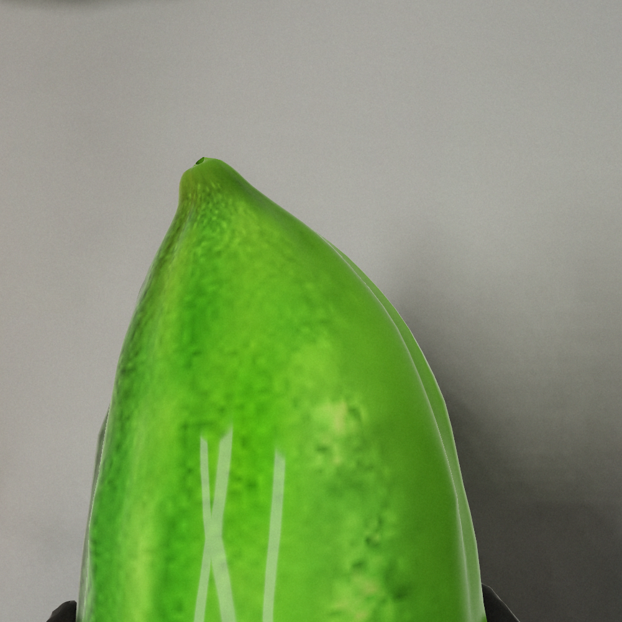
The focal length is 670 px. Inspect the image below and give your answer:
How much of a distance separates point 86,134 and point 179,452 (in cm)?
17.1

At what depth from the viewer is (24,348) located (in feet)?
0.71

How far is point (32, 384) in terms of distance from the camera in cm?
21.8

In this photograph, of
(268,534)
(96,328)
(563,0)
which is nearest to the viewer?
(268,534)

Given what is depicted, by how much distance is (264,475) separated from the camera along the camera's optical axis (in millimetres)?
64

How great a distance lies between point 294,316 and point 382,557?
25 millimetres

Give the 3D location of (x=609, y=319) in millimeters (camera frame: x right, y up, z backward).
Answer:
(83, -2, -190)

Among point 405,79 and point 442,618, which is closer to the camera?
point 442,618

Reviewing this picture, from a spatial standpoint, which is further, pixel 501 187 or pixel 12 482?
pixel 12 482

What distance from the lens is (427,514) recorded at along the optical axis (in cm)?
6.7

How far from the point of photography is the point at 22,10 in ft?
0.70

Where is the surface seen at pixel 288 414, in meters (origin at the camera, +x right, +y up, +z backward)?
(-0.002, -0.010, -0.065)

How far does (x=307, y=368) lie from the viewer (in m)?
0.07

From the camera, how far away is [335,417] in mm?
66

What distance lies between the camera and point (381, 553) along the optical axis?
0.06 meters

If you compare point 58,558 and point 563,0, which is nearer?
point 563,0

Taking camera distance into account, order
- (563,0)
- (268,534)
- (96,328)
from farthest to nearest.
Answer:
(96,328) → (563,0) → (268,534)

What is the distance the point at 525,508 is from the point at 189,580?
0.507 feet

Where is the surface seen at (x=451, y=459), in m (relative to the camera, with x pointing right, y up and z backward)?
(0.016, -0.017, -0.077)

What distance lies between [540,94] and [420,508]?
15.6 centimetres

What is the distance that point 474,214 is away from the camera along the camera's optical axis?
19.4cm

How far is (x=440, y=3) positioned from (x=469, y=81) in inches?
0.95

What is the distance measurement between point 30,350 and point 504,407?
0.491 ft
